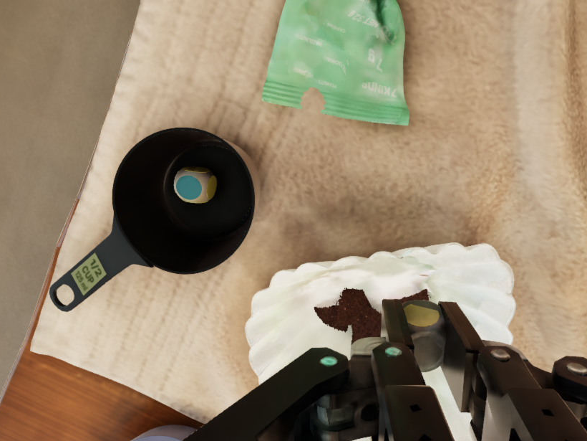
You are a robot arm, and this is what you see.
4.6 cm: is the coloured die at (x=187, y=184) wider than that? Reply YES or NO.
NO

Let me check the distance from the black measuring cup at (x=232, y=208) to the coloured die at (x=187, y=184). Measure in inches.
My estimate is 1.3 in.

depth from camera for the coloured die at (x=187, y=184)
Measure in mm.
Looks like 252 mm.

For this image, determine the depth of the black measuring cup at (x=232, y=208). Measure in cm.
Around 27.4 cm.

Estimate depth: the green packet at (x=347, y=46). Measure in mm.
Looks like 231 mm.

